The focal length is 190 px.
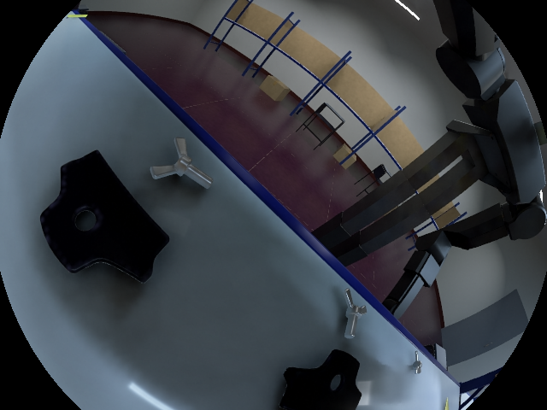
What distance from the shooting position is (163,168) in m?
0.062

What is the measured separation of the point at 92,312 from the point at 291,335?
0.066 m

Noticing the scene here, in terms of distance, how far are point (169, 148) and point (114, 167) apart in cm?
2.8

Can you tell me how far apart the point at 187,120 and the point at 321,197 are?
1895 mm

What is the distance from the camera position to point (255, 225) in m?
0.083

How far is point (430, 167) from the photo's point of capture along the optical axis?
0.352m

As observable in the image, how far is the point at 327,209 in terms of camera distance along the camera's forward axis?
1.850 m

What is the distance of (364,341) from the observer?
0.264ft

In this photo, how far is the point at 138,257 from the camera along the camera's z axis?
1.65 inches

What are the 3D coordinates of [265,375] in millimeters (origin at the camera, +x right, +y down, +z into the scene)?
(-3, 56, 46)

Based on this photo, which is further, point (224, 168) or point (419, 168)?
point (419, 168)

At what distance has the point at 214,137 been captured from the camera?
1403mm

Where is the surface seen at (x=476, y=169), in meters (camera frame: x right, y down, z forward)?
(0.510, -0.089, 0.288)

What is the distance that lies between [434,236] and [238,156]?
134.0 cm

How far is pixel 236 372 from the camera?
1.67 inches

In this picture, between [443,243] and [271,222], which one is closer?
[271,222]

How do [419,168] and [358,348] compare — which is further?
[419,168]
